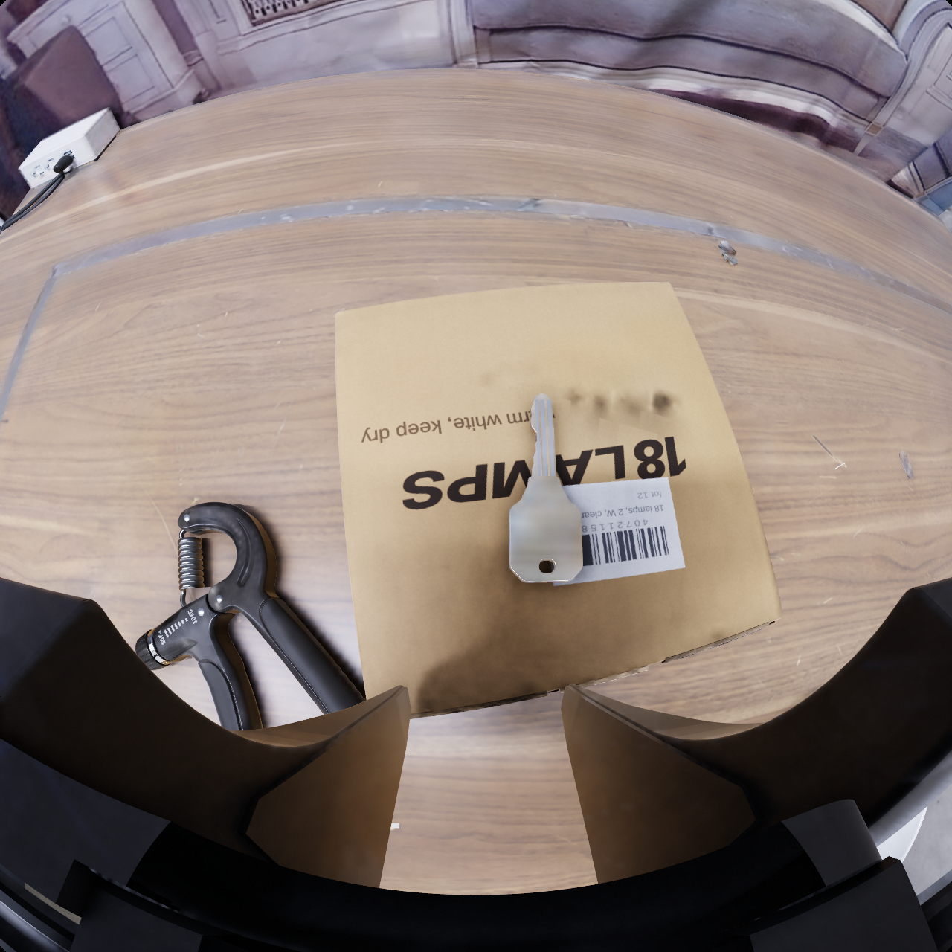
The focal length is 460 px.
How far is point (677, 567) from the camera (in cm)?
15.1
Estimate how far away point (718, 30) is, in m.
0.298
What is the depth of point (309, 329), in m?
0.267
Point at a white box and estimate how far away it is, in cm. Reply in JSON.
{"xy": [92, 130], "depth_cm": 30.8}
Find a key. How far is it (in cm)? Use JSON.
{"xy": [546, 515], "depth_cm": 14.8}
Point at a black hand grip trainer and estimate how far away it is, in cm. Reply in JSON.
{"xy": [252, 592], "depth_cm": 20.1}
